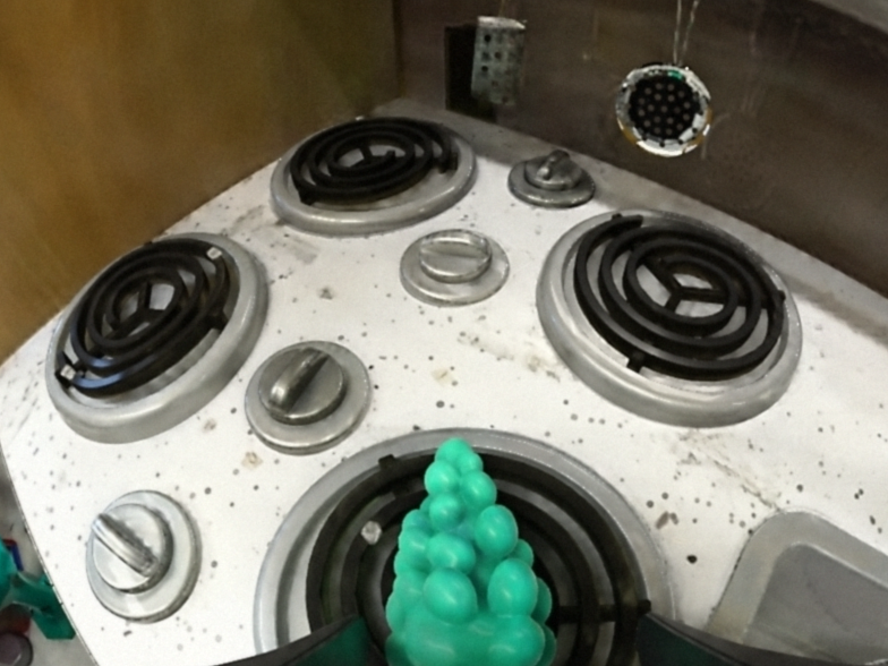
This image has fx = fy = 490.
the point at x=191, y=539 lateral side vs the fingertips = left
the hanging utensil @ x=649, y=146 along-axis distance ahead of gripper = 16.8 cm
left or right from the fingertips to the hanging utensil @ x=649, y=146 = right
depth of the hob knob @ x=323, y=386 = 17.9 cm
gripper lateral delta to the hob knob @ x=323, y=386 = 6.7 cm left
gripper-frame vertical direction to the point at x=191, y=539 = down
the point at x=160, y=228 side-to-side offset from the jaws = 21.4 cm left
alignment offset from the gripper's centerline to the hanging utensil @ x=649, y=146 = 7.4 cm right, 10.5 cm up
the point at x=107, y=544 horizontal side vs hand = left
